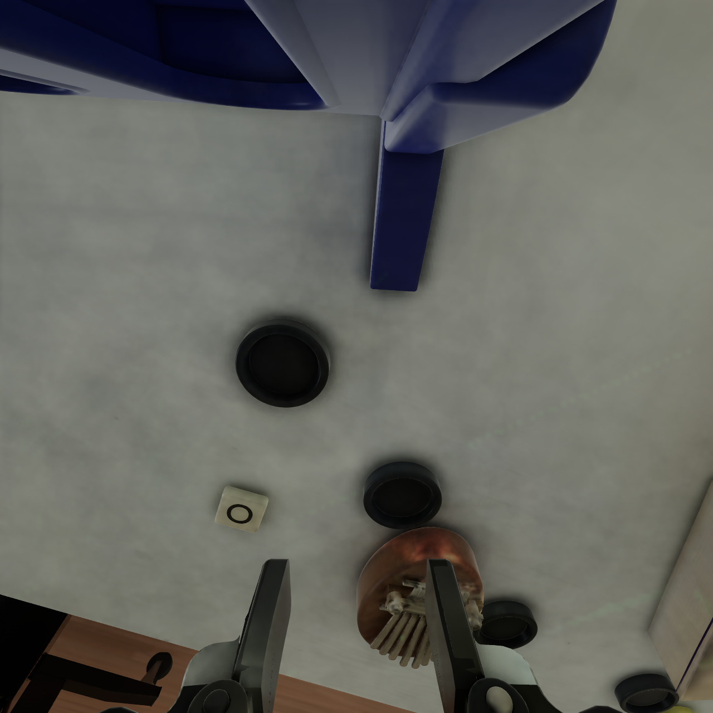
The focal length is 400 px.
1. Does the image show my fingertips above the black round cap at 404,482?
No.
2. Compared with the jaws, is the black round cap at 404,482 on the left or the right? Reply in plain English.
The answer is right.
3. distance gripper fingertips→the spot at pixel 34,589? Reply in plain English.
My estimate: 7.3 inches.
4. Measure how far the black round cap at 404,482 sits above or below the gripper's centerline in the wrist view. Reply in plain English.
You need 0.4 inches up.
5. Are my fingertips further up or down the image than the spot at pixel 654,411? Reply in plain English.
The fingertips are further down in the image.
